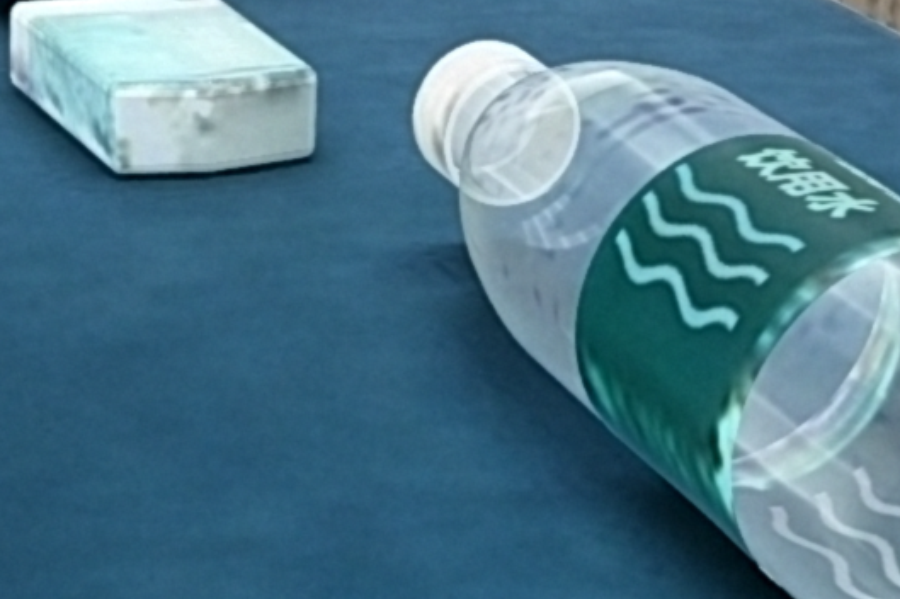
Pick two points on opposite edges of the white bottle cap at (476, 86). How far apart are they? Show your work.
Physical size ~ 3.1 cm
Edge pixels: (423, 155), (509, 44)
Size in pixels = sqrt((509 - 423)**2 + (155 - 44)**2) = 140 px
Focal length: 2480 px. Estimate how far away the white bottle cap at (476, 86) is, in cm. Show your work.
Distance from the camera = focal length * physical size / size in pixels = 2480 * 3.1 / 140 = 54.9 cm
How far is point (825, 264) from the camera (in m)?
0.395
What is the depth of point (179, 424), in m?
0.465
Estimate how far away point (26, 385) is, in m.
0.476
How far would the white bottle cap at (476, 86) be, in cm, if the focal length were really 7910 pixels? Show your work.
Distance from the camera = focal length * physical size / size in pixels = 7910 * 3.1 / 140 = 175.2 cm
